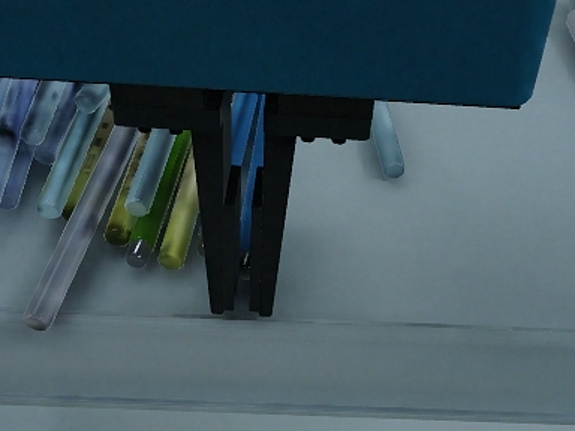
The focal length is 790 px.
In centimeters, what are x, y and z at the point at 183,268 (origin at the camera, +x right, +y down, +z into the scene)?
(-3.5, 1.8, 26.7)

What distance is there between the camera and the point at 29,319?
0.24 metres

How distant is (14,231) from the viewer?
27.6cm

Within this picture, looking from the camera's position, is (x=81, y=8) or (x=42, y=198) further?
(x=42, y=198)

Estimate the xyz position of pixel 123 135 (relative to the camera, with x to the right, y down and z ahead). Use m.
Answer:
(-0.059, -0.029, 0.287)

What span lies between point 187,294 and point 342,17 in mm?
118

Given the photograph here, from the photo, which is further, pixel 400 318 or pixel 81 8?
pixel 400 318

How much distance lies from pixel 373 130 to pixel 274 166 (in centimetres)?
10.7

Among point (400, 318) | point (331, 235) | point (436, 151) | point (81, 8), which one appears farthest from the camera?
point (436, 151)

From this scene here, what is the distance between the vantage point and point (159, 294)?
0.850ft

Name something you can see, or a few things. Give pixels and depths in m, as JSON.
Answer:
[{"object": "pinkish-grey pen", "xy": [93, 189], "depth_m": 0.269}]

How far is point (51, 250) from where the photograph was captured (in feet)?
0.89

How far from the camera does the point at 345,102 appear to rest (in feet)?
0.64

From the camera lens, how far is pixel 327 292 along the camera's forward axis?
0.26 metres

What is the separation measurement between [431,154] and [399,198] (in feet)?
0.10

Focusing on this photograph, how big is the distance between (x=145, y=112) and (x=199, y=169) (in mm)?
25

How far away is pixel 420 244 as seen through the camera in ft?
0.92

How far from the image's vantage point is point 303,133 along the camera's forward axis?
0.20m
